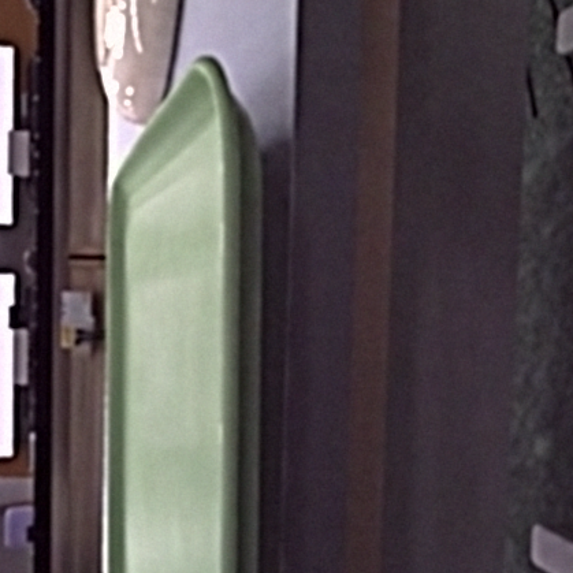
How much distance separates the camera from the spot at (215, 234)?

16.8 centimeters

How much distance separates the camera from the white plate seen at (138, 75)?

34.0 centimeters

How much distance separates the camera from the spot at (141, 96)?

35.1 centimeters

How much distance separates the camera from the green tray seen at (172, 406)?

22.6 centimeters

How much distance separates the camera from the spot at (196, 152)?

18.8 centimeters

